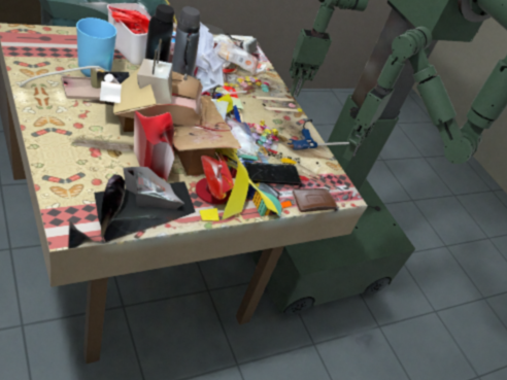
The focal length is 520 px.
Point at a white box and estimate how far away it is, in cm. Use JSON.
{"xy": [162, 87], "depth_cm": 135.6}
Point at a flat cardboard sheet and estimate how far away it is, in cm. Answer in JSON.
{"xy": [190, 140], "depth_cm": 131.8}
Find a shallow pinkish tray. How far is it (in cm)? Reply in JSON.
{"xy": [77, 85], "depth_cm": 146.0}
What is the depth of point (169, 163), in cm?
128.3
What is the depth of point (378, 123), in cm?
174.0
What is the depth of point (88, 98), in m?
1.437
